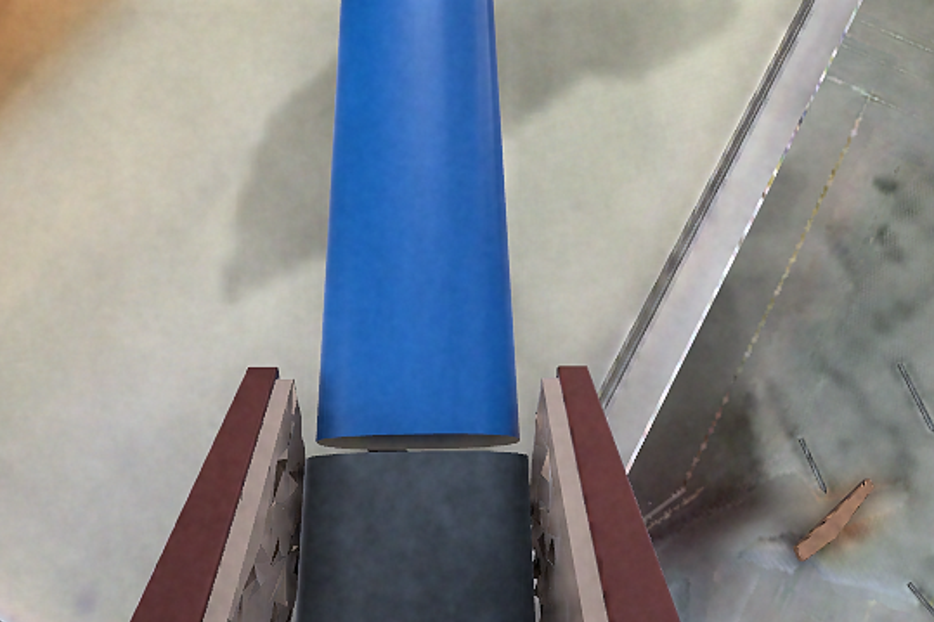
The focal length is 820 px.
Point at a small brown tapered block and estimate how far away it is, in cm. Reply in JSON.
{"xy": [808, 546], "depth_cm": 50.4}
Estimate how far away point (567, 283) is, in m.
0.140
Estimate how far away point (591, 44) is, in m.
0.152
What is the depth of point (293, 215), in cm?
14.5
